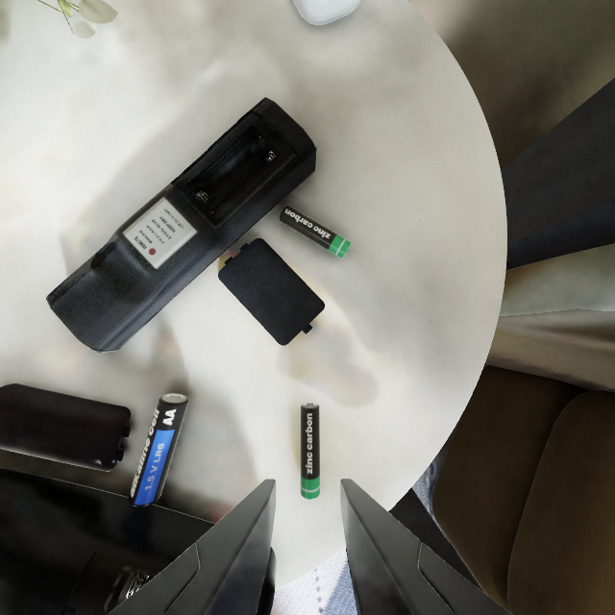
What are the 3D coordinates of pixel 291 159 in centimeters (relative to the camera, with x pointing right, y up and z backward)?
(-0.8, 7.8, -11.3)

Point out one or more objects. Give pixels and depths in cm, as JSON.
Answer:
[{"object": "matte black remote", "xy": [128, 294], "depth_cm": 10.7}, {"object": "dark battery cover", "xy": [20, 430], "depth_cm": 10.8}, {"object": "leafy plant", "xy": [92, 7], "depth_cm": 11.9}, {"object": "matte black battery cover", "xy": [244, 280], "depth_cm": 12.3}]

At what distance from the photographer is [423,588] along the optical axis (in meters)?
0.037

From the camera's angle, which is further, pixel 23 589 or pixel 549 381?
pixel 549 381

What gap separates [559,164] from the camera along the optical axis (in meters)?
0.238

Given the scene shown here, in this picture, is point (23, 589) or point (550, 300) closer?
point (23, 589)

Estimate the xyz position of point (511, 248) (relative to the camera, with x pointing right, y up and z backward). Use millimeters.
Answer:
(270, 78, -283)

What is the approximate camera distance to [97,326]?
0.106m

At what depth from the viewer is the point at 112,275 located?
10.8 cm

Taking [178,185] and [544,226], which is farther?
[544,226]

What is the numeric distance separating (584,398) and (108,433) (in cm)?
72.2

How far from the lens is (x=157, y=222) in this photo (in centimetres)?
10.7

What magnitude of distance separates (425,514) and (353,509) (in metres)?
0.589

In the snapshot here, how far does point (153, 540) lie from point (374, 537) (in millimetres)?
109

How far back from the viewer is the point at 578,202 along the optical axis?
0.209 metres

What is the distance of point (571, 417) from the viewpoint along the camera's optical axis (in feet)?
1.356

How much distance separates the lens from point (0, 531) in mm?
89

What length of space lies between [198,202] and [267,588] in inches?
7.13
